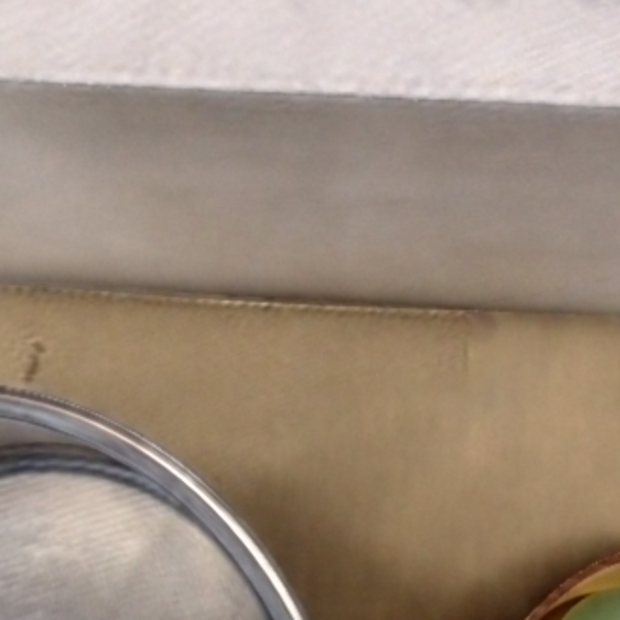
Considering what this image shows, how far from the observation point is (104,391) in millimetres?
181

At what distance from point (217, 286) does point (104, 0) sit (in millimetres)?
93

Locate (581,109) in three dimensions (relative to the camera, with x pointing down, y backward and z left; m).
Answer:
(-0.027, -0.096, -0.039)

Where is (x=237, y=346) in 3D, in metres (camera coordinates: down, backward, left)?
(0.013, -0.184, 0.022)

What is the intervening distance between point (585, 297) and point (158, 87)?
12.3cm

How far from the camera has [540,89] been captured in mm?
95

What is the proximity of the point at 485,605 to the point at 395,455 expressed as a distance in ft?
0.15

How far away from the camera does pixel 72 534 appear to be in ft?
0.30

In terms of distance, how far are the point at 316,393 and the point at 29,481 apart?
96 mm

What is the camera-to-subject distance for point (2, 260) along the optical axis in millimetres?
180

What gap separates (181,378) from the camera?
182mm

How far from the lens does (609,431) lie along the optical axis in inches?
6.68

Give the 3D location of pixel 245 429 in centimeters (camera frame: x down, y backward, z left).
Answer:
(3.7, -17.5, 1.9)

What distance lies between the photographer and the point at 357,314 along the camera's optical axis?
18.5 cm

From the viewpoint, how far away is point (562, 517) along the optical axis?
0.16 metres

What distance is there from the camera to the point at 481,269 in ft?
0.51

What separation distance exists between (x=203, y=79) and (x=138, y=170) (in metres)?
0.03

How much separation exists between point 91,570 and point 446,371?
0.12m
